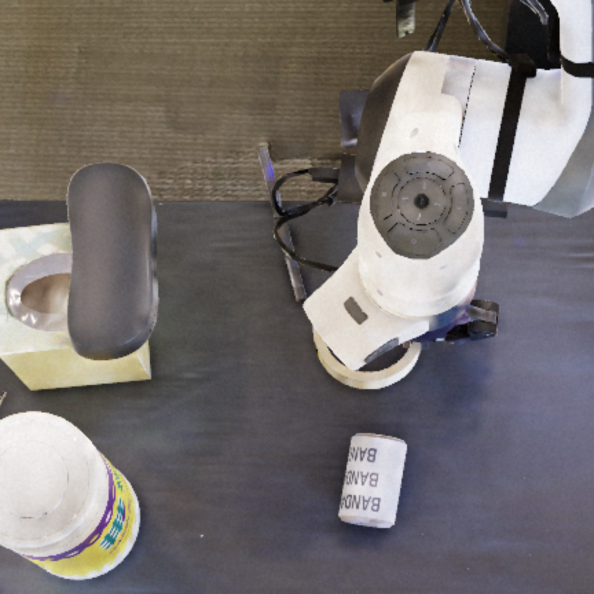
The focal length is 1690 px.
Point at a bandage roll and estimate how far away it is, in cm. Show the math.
Pixel: (374, 476)
Endpoints: (365, 525), (380, 434)
Size in pixels = sqrt((380 - 365)^2 + (525 - 434)^2) = 92 px
Actual size ≈ 7.7 cm
Depth = focal length * actual size / size in pixels = 1690 * 7.7 / 92 = 141.4 cm
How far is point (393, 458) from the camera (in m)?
1.416
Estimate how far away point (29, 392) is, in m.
1.522
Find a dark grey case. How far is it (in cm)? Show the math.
Pixel: (129, 314)
Endpoints: (112, 162), (112, 358)
Size in pixels = 358 - 162 = 196 px
Actual size ≈ 16.4 cm
Depth = focal length * actual size / size in pixels = 1690 * 16.4 / 196 = 141.4 cm
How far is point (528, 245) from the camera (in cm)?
148.9
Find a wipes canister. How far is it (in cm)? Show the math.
Pixel: (90, 506)
Endpoints: (3, 545), (98, 451)
Size in pixels = sqrt((98 - 3)^2 + (545 - 451)^2) = 134 px
Actual size ≈ 10.1 cm
Depth = focal length * actual size / size in pixels = 1690 * 10.1 / 134 = 127.4 cm
